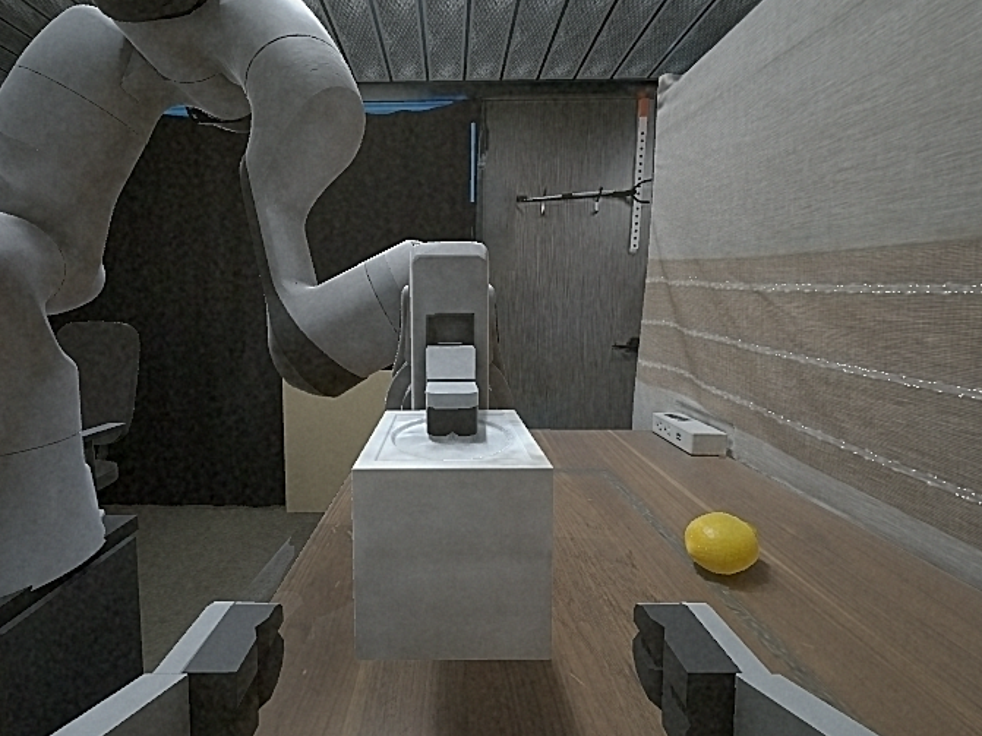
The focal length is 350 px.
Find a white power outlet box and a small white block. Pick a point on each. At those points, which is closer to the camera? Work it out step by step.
White power outlet box: pixel (707, 445), depth: about 69.9 cm
Small white block: pixel (464, 584), depth: about 9.4 cm
Compare the depths: 9.4 < 69.9
Answer: small white block
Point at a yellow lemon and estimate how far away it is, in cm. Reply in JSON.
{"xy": [732, 539], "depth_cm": 37.9}
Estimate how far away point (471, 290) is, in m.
0.160
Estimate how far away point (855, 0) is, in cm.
47.6
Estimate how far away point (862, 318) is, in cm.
47.0
